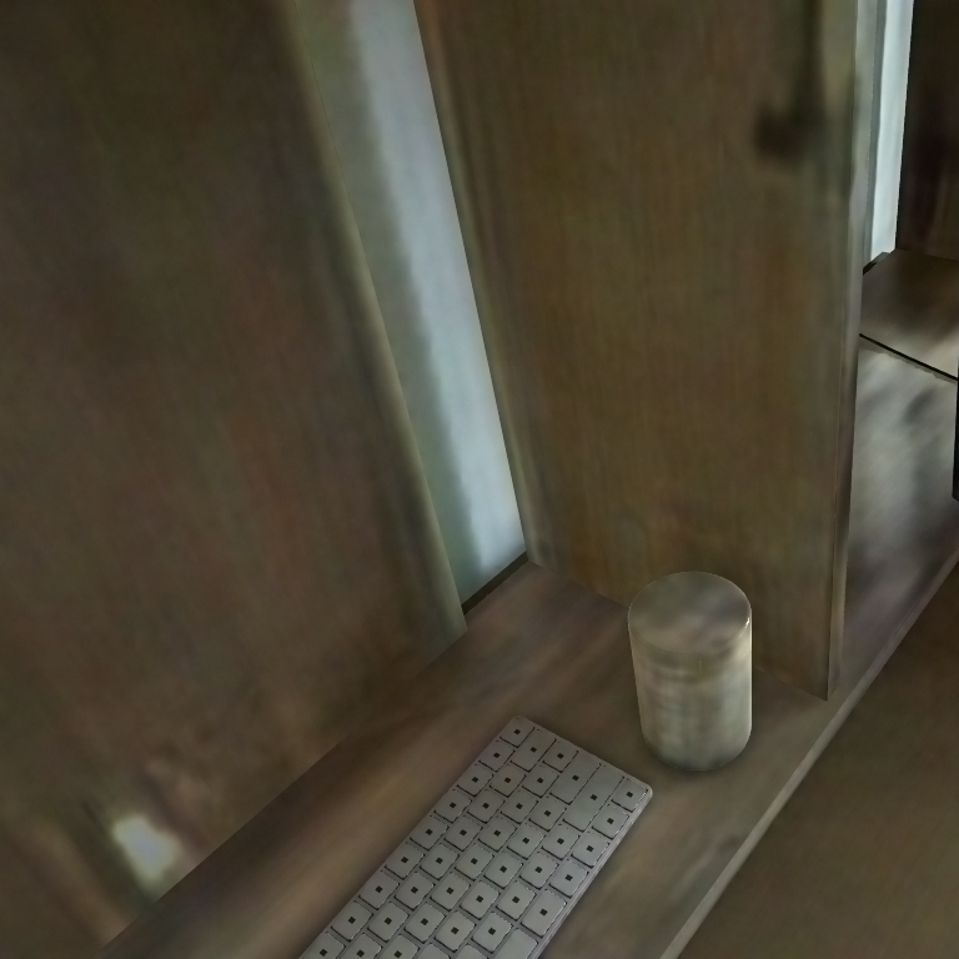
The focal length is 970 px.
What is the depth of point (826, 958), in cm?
47.5
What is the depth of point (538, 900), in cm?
48.6
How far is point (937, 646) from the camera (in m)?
0.627
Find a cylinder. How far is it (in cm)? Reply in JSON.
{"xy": [672, 661], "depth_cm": 49.2}
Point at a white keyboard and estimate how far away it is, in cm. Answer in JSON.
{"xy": [466, 887], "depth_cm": 49.3}
